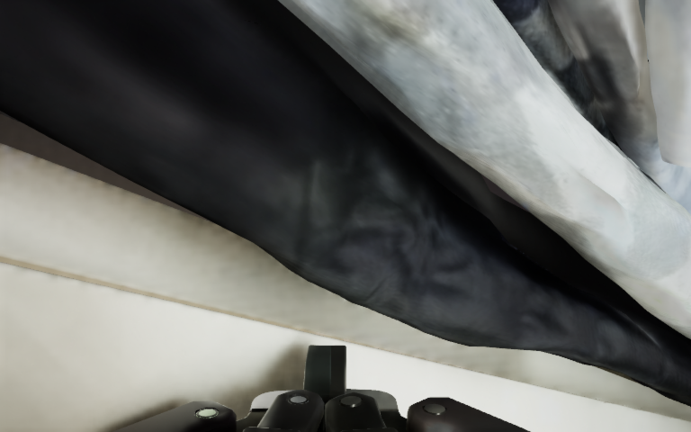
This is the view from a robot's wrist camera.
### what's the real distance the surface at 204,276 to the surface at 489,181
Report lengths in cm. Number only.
16.6

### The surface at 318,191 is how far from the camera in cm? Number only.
18.4

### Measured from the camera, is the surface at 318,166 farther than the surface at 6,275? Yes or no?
yes

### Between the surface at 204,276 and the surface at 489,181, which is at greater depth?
surface at 489,181

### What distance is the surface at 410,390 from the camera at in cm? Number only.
26.6

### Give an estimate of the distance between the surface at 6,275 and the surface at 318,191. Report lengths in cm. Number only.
7.5

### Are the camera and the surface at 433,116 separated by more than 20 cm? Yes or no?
no

